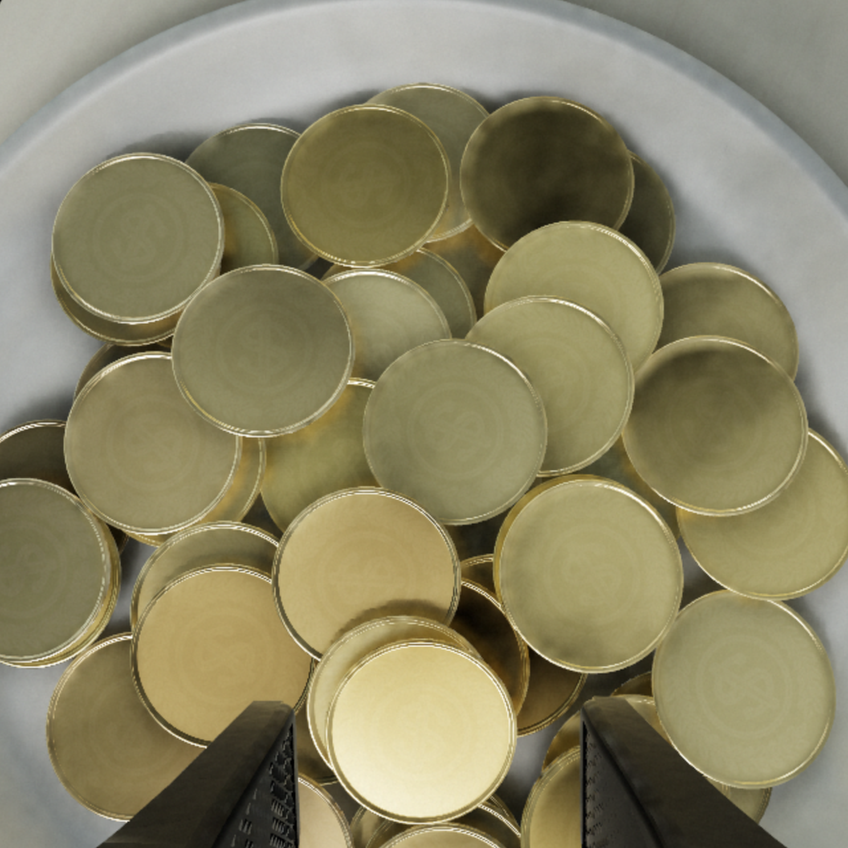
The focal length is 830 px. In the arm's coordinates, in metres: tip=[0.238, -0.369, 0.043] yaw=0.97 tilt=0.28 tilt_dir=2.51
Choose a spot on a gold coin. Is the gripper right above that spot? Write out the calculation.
Gold coin: pixel (427, 749)
Going straight down, the gripper lands at: (437, 691)
Error right in the picture: about -0.001 m
Error up in the picture: about -0.011 m
Picture right, in the arm's axes = (cos(yaw), sin(yaw)) = (cos(0.97), sin(0.97)) = (0.565, 0.825)
Picture up, in the arm's axes = (-sin(yaw), cos(yaw)) = (-0.825, 0.565)
Move = error right * picture right + error up * picture up = -0.001 * (0.565, 0.825) + (-0.011) * (-0.825, 0.565) = (0.009, -0.007) m
Target = tip + move = (0.238, -0.369) + (0.009, -0.007) = (0.247, -0.376) m
Length of the move = sqrt(0.009^2 + (-0.007)^2) = 0.011 m
Lined up (within 0.02 m)? 0.011 < 0.02, so yes
